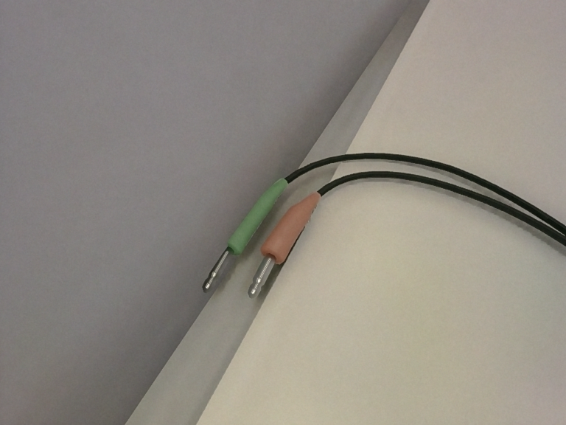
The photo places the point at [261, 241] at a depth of 104 millimeters.
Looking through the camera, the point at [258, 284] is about 80 millimeters away.
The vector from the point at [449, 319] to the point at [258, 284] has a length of 51 millimeters.
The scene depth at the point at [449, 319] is 80 millimeters.
